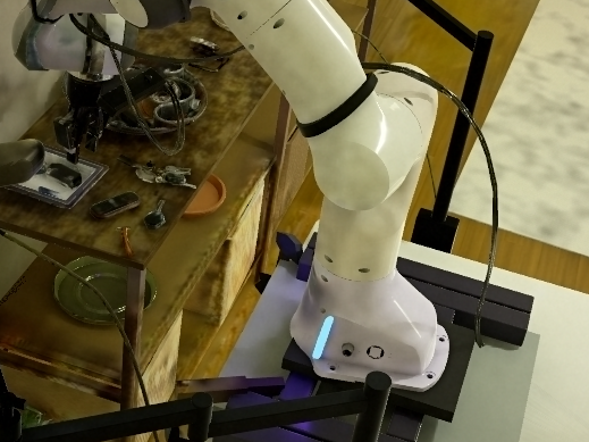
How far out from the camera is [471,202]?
3432mm

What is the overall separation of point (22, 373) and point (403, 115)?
1.203 metres

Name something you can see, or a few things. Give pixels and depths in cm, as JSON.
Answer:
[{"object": "black oblong fob", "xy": [74, 178], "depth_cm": 200.7}, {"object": "dark elongated rounded gadget", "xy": [115, 202], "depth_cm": 197.9}]

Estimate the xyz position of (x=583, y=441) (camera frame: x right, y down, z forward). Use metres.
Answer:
(0.405, 0.309, 1.569)

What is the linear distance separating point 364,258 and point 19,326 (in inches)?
39.22

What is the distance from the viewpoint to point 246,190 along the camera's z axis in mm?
2641

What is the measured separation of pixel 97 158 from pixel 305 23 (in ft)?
2.902

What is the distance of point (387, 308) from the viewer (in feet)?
4.879

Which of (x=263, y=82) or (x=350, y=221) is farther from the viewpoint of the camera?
(x=263, y=82)

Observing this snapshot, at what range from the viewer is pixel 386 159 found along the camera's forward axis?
1284mm

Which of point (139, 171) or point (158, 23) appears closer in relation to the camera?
point (158, 23)

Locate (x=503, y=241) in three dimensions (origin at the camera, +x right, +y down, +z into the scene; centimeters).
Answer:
(61.6, 6.0, 331.3)

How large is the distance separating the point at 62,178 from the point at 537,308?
85.0 cm

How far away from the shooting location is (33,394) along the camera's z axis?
7.467 ft

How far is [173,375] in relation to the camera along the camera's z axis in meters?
2.481

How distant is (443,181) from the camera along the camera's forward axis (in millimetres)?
1814

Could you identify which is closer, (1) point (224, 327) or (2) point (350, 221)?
(2) point (350, 221)

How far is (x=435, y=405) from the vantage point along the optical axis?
149.3 centimetres
